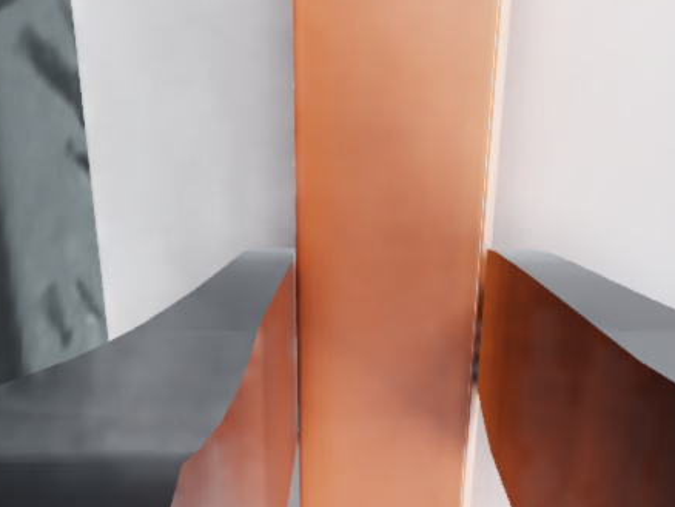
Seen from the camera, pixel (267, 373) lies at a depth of 0.071m.
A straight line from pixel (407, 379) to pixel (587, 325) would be 0.030m long.
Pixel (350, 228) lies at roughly 0.086m from the camera.
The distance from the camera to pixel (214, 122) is 0.116m.
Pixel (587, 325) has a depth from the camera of 0.067m.
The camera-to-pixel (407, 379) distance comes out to 0.093m.
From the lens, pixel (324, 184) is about 0.084m away.
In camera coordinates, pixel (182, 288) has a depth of 0.130m.
